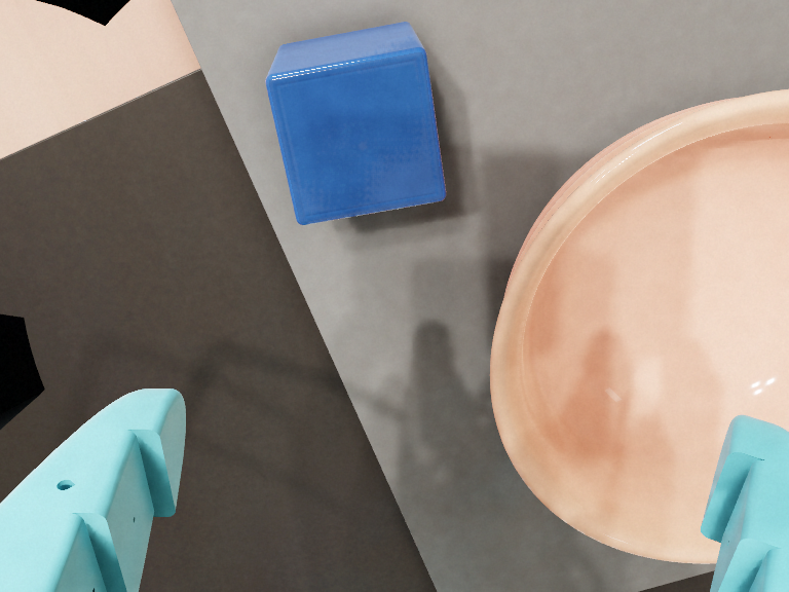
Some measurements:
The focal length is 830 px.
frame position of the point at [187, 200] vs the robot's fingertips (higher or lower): Higher.
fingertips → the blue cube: 8 cm.
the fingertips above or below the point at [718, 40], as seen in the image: Below.
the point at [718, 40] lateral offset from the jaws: Right 8 cm.
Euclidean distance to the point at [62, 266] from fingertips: 14 cm.
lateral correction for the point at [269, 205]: Left.
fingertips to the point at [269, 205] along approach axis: 11 cm.
